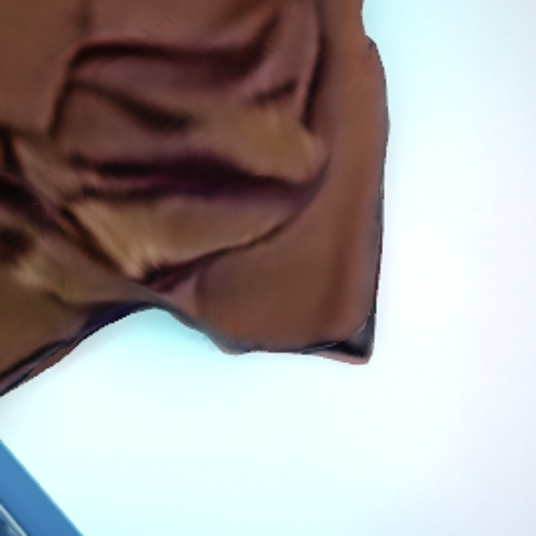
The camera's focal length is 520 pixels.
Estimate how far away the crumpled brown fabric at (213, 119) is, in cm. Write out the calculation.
Physical size ≈ 8.5 cm
Edges: (92, 111), (389, 132)
Apparent size = √((389 − 92)² + (132 − 111)²) = 298 px
Depth = focal length × physical size ÷ apparent size = 520 × 8.5 ÷ 298 = 14.8 cm
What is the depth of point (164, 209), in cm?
13.9
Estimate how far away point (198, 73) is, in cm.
13.7
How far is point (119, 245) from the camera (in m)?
0.135
